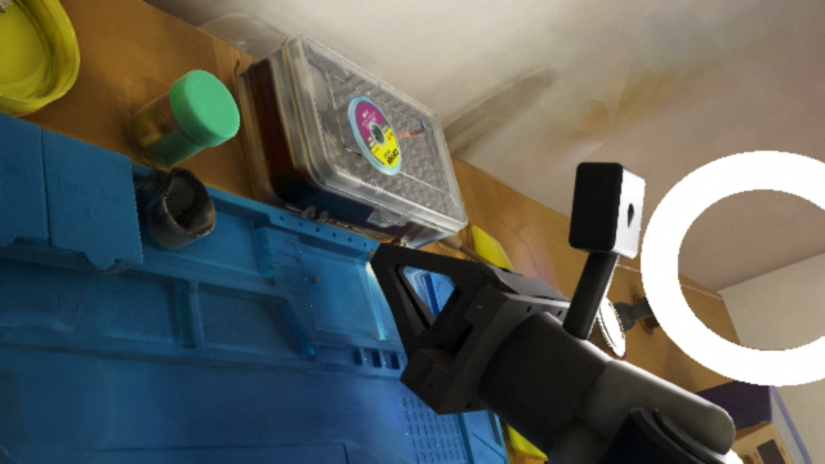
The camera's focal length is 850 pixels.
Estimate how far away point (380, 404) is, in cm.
47.9
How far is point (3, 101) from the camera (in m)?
0.323
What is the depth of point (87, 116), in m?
0.376
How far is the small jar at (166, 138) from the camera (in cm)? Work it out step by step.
True span ≈ 3.0 cm
Edges: (144, 105), (181, 161)
Apparent span = √((181 - 144)² + (161 - 105)²) = 67 px
Depth = focal length × true span / apparent span = 850 × 3.0 / 67 = 38.1 cm
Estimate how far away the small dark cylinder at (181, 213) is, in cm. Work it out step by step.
True span ≈ 2.8 cm
Edges: (158, 190), (203, 235)
Apparent span = √((203 - 158)² + (235 - 190)²) = 64 px
Depth = focal length × true span / apparent span = 850 × 2.8 / 64 = 37.2 cm
